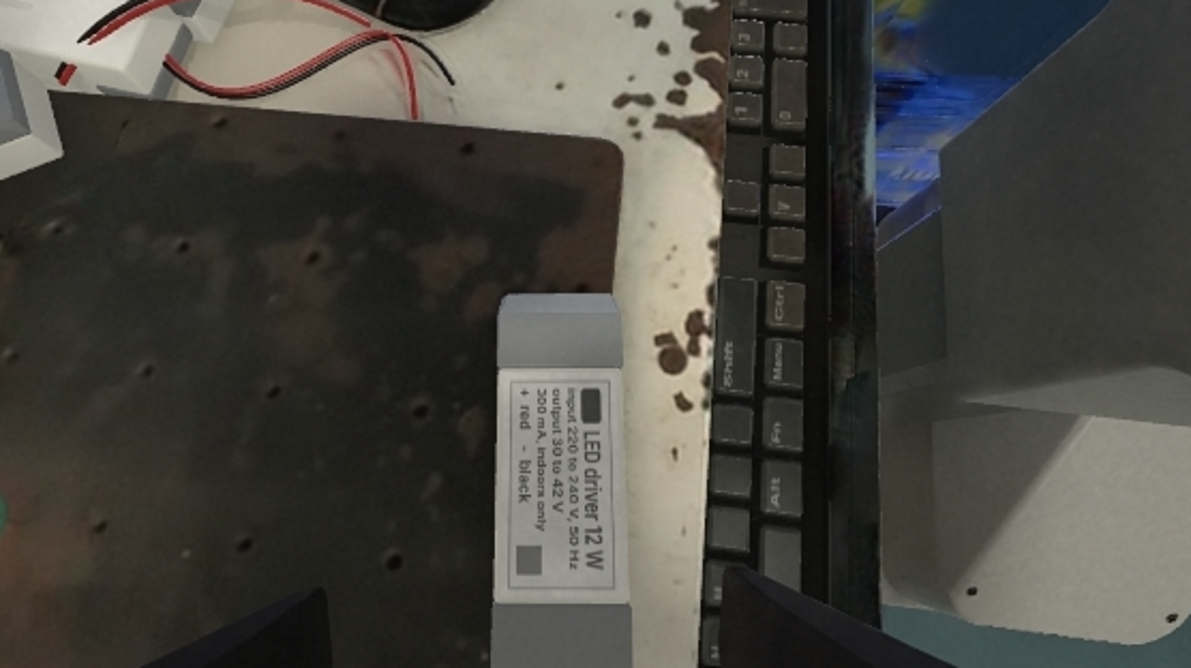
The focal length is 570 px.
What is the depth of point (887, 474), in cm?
66.1
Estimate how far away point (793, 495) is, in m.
0.207
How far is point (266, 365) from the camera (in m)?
0.161
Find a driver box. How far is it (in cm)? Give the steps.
Position in the image: (568, 439)
Opposite edges: (495, 495), (624, 495)
Size in pixels = 624 − 495 = 129 px
Physical size ≈ 3.0 cm
Distance = focal length × physical size / size in pixels = 570 × 3.0 / 129 = 13.3 cm
